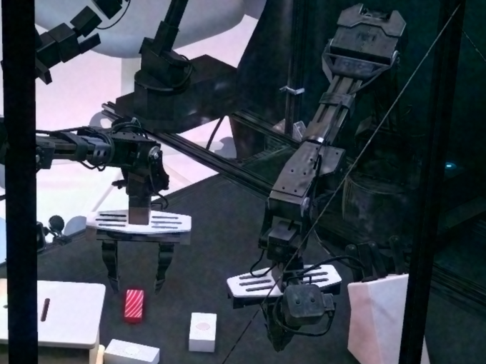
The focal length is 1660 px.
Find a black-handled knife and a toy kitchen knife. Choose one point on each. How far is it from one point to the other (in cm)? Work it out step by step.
Black-handled knife: at (399, 260), depth ≈ 230.8 cm
Toy kitchen knife: at (374, 249), depth ≈ 230.1 cm
Offset across the image ≈ 3.9 cm
Depth offset = 230.8 - 230.1 = 0.7 cm
Total distance = √(offset across the image² + depth offset²) = √(3.9² + 0.7²) = 4.0 cm
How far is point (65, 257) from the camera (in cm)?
257.1
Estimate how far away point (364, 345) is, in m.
2.318
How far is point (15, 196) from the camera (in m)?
1.440
